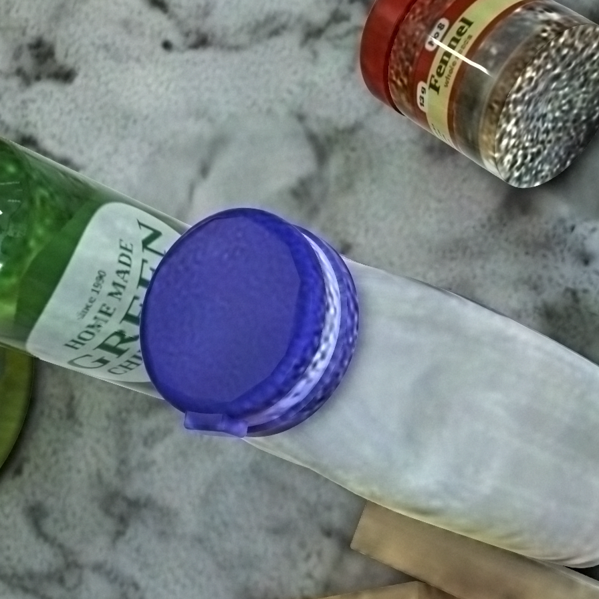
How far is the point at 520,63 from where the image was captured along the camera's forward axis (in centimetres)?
37.7

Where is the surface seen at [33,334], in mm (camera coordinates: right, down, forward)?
(-66, 9, 404)

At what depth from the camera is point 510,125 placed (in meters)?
0.384

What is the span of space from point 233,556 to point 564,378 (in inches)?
5.90

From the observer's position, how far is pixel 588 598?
1.162 ft

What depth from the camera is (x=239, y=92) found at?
0.483 metres

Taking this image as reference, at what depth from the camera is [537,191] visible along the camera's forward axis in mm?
417

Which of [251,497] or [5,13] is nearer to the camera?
[251,497]

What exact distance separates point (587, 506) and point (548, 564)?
3.0 centimetres

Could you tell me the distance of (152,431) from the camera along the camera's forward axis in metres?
0.469

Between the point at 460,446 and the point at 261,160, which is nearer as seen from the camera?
the point at 460,446

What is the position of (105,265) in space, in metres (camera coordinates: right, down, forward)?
(-0.049, -0.008, 0.406)

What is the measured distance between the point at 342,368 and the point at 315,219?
0.561 feet

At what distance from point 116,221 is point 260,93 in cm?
8.5

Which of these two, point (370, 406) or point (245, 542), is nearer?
point (370, 406)

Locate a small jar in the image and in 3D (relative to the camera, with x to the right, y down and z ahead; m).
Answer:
(555, 72), at (0.061, -0.054, 0.387)

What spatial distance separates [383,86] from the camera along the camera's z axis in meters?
0.411

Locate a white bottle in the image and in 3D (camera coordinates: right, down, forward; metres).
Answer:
[417,430], at (0.022, 0.024, 0.297)

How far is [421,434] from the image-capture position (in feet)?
0.977
